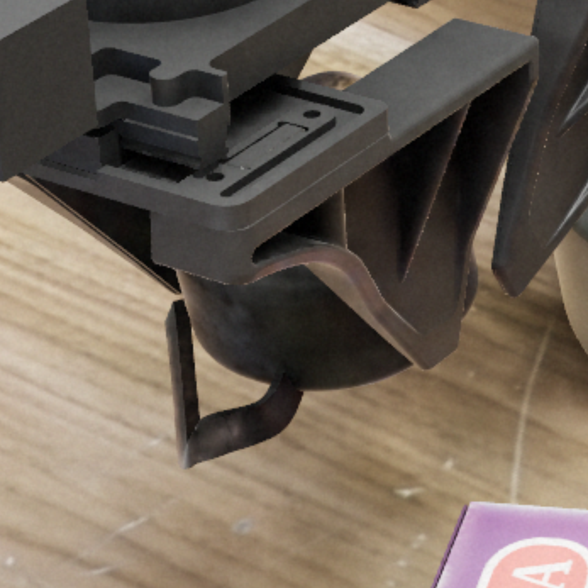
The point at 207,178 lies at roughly 62.7 centimeters from the camera.
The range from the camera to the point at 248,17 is 64.6 centimeters.
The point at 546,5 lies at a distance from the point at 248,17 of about 9.0 centimeters.
